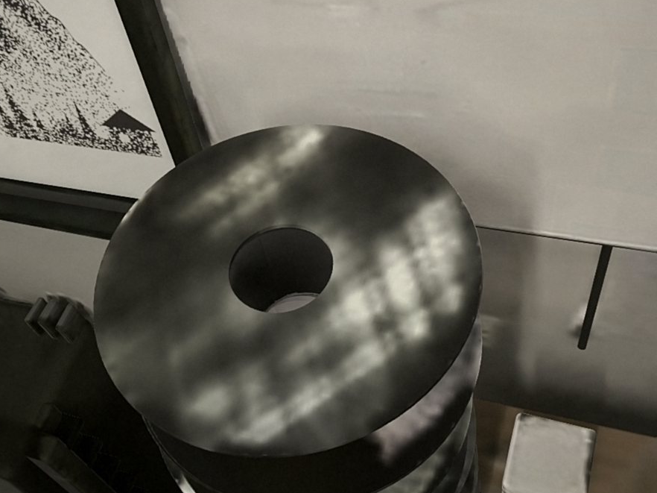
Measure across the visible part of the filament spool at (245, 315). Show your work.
Physical size: about 19.1 cm
Edges: (93, 312), (480, 320)
Size in the image = sqrt((480 - 93)^2 + (320 - 312)^2) = 387 px
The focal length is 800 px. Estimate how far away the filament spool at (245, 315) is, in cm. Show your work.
Distance = focal length * physical size / size in the image = 800 * 19.1 / 387 = 39.5 cm
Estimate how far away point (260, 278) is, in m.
0.45
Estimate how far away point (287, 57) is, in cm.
56.5
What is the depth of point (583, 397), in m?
0.85
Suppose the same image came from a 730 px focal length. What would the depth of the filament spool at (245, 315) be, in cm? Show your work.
Distance = focal length * physical size / size in the image = 730 * 19.1 / 387 = 36.0 cm
